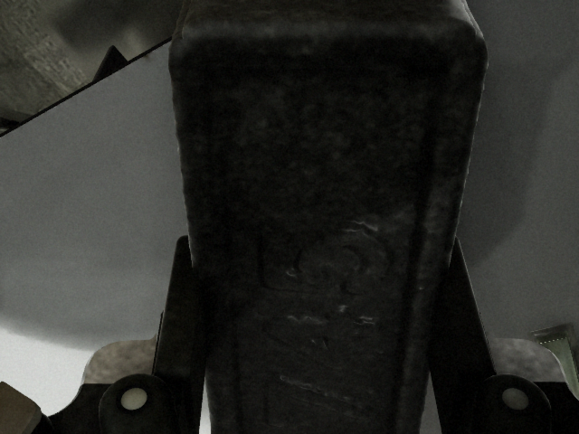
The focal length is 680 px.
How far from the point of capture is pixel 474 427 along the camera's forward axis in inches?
4.18

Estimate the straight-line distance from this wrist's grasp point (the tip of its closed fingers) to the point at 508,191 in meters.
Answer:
0.061

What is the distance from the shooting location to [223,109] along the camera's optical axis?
112 millimetres

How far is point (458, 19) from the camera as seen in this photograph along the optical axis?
4.05 inches

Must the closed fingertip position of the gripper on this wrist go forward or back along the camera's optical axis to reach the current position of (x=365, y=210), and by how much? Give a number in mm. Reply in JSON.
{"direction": "back", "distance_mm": 31}

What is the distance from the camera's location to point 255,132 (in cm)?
11.4

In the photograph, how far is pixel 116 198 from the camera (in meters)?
0.188

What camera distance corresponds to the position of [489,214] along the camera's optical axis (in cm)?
18.5

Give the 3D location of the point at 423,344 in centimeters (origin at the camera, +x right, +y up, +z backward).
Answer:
(2.8, -2.7, -14.2)

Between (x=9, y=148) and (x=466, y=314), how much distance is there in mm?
125

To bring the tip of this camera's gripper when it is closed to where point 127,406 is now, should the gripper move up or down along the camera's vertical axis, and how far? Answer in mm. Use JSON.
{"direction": "down", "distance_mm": 20}

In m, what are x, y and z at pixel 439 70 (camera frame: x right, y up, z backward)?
(0.023, 0.023, -0.107)

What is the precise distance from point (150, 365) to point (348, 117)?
0.181ft

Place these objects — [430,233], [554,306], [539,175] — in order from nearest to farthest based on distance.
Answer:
[430,233] < [539,175] < [554,306]

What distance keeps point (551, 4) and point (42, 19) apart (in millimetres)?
1129

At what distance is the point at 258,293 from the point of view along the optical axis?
5.36 inches

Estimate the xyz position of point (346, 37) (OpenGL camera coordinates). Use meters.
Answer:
(0.009, 0.027, -0.103)

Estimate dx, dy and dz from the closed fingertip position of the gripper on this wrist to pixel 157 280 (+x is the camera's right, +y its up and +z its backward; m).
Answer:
(-0.046, -0.009, -0.052)

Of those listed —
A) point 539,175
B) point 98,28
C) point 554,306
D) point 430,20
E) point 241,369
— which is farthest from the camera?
point 98,28

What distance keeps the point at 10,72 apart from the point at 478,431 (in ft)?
4.084

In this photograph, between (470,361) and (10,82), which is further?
(10,82)

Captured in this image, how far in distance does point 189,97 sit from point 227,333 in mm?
54

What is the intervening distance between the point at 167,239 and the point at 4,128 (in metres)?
1.179

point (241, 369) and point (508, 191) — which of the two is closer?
point (241, 369)

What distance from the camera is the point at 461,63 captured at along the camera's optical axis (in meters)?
0.105

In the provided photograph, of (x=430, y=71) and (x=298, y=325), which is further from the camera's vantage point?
(x=298, y=325)

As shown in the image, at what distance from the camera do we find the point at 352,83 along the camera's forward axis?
0.357 ft
